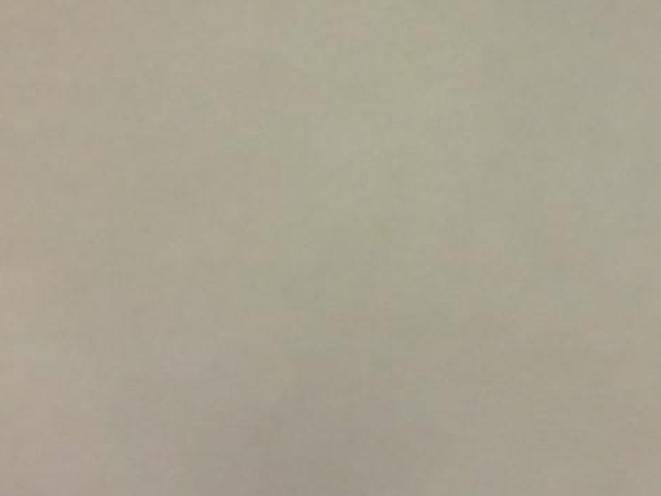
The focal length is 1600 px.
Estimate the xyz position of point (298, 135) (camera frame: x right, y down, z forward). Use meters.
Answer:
(-0.005, -0.016, 0.228)

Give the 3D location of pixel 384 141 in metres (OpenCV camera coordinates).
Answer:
(0.008, -0.015, 0.229)

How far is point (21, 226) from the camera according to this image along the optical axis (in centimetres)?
22.2

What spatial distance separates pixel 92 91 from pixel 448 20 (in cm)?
5.2

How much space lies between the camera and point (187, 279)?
225 mm

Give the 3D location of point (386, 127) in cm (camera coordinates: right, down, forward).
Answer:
(0.8, -1.7, 22.9)

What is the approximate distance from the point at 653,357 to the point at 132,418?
7.6 cm

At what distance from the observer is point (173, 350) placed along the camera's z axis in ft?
0.739

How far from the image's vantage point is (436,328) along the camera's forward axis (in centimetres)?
23.0

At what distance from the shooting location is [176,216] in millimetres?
225

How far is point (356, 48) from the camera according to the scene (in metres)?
0.229

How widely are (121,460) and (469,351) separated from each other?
0.052 m

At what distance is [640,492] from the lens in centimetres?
23.5

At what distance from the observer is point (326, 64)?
0.749 feet

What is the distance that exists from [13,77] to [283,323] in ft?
0.169

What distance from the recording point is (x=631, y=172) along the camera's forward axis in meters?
0.234
